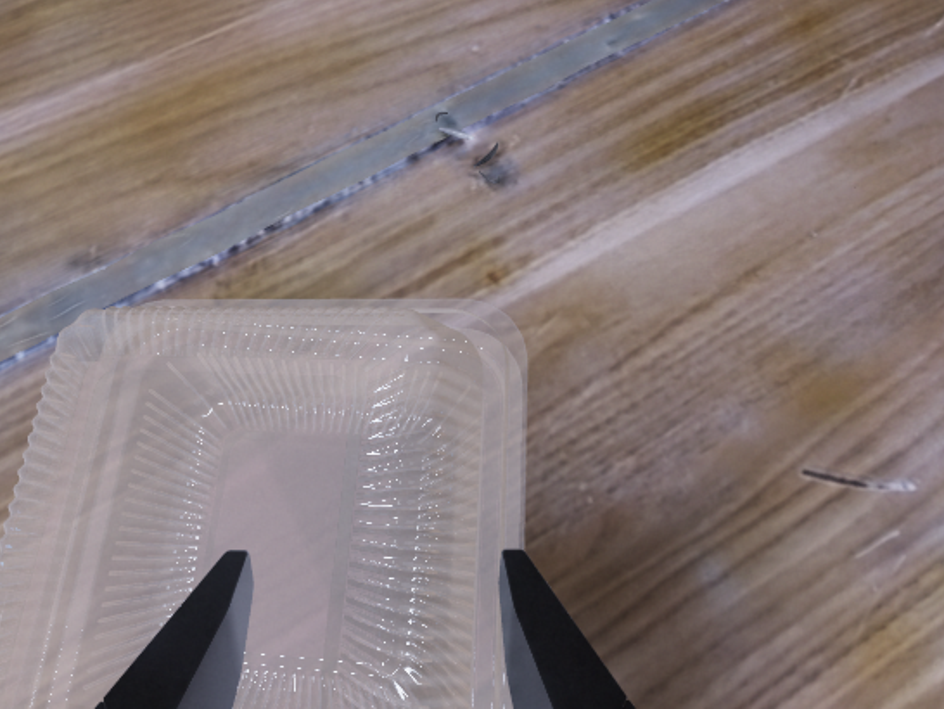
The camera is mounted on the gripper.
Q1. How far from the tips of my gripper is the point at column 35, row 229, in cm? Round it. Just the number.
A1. 22

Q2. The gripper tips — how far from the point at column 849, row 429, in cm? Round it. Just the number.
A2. 20

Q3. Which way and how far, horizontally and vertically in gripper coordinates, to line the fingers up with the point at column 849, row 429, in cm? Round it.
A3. right 16, down 5

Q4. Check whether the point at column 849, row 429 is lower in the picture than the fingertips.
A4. no

